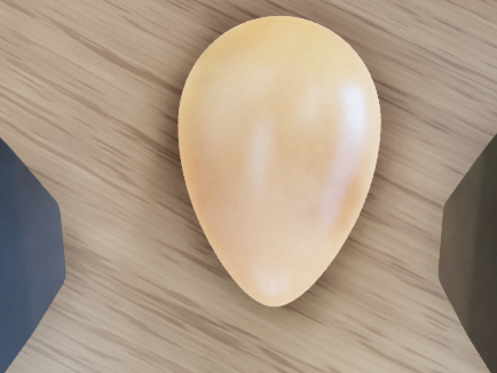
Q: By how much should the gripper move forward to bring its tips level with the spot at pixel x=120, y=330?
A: I'd say 1.6cm.
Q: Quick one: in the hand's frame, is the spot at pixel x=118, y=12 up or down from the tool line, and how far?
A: You'd move 2.8cm up.
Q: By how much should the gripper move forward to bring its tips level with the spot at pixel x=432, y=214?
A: I'd say 2.4cm.
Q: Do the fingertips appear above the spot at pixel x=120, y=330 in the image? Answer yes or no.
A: Yes.
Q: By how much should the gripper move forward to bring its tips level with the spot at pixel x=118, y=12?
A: I'd say 3.8cm.
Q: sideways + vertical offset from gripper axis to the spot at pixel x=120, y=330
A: Jog 2.4cm left and 2.5cm down.
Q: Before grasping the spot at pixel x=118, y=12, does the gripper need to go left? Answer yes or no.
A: Yes
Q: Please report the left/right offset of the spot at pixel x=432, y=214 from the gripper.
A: It comes to 3.2cm right.
